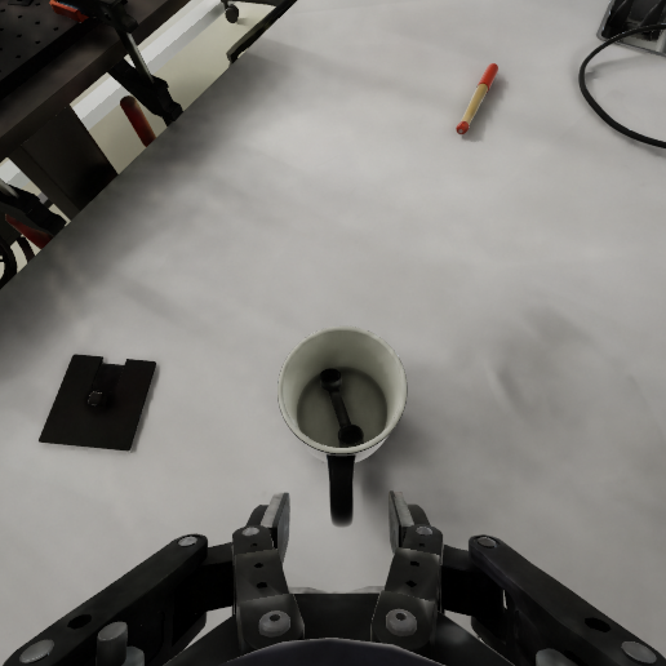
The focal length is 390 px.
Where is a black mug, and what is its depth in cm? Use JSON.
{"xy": [309, 417], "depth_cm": 32.6}
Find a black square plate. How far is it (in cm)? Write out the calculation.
Pixel: (111, 418)
Edges: (92, 447), (102, 356)
Size in pixels = sqrt((102 - 92)**2 + (447 - 356)**2) = 92 px
True size ~ 7.9 cm
Depth = focal length * true size / size in pixels = 390 * 7.9 / 92 = 33.5 cm
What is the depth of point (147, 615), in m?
0.100
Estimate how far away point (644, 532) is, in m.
0.297
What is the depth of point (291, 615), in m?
0.082
